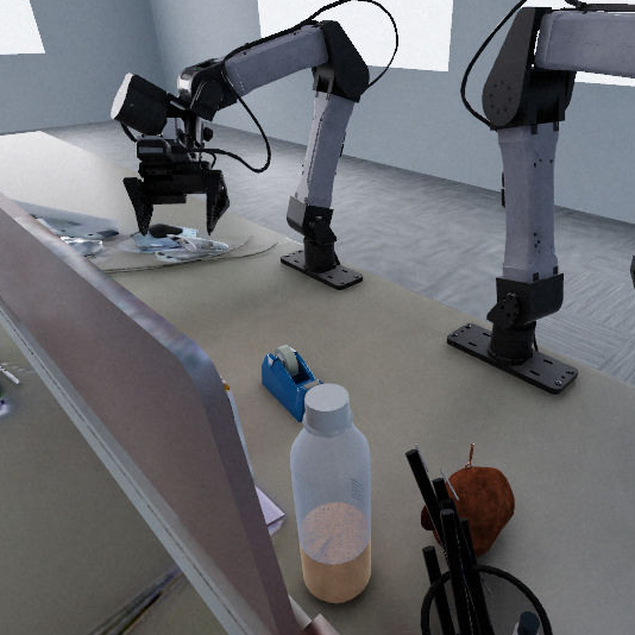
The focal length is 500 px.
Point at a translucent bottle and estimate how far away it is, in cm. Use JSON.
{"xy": [329, 577], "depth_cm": 42.8}
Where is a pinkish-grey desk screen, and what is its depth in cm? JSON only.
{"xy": [184, 459], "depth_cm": 29.1}
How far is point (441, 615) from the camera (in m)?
0.372
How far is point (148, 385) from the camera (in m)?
0.287
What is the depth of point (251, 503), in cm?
25.8
